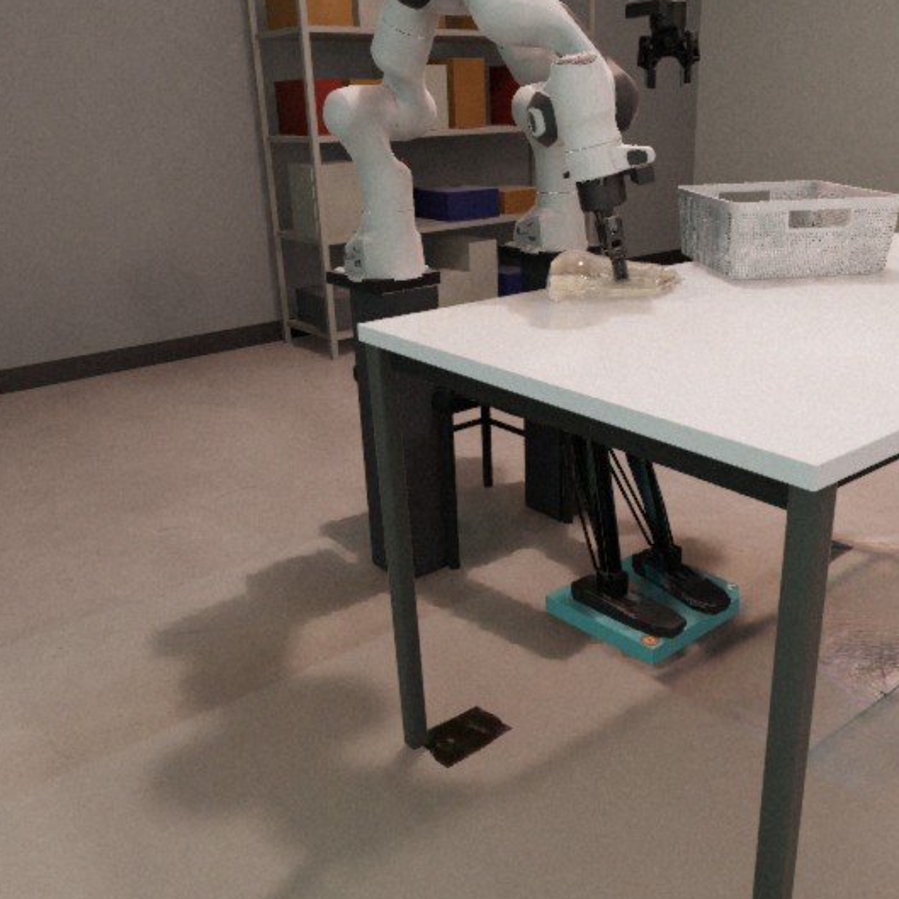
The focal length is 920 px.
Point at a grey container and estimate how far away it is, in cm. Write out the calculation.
Pixel: (707, 228)
Endpoints: (681, 234), (895, 225)
Size in pixels = sqrt((895 - 681)^2 + (234 - 225)^2) = 214 px
Physical size: about 39.5 cm
Distance from the camera = focal length * physical size / size in pixels = 920 * 39.5 / 214 = 169.8 cm
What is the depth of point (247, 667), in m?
1.85
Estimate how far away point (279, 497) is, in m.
2.67
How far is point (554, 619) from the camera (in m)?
1.99
